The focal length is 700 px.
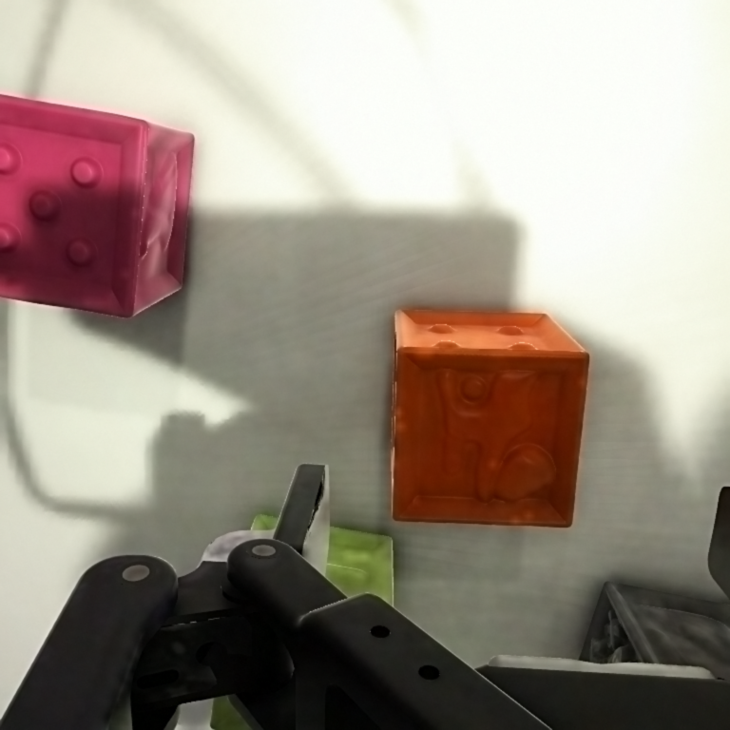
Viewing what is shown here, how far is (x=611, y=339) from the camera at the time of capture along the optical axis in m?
0.247

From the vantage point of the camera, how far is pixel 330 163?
23.4cm

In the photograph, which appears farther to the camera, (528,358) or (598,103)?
(598,103)

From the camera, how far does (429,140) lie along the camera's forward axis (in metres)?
0.231

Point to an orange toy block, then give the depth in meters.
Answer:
(456, 396), 0.201 meters

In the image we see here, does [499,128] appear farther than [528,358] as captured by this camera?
Yes

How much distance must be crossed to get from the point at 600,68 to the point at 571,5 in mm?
21

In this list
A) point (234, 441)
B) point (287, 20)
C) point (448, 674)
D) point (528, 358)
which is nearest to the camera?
point (448, 674)

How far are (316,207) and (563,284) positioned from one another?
0.291ft

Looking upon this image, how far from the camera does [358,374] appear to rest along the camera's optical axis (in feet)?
0.832

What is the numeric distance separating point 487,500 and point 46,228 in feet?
0.483

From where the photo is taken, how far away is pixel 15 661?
29.3 centimetres

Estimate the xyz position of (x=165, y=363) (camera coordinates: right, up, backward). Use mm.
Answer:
(-72, 1, -255)

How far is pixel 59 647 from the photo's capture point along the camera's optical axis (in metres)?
0.089

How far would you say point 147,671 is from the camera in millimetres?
105

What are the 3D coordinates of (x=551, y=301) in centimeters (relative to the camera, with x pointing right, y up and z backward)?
(6.5, 2.2, -24.4)

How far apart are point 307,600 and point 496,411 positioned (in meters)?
0.112

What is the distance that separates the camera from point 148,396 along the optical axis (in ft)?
0.850
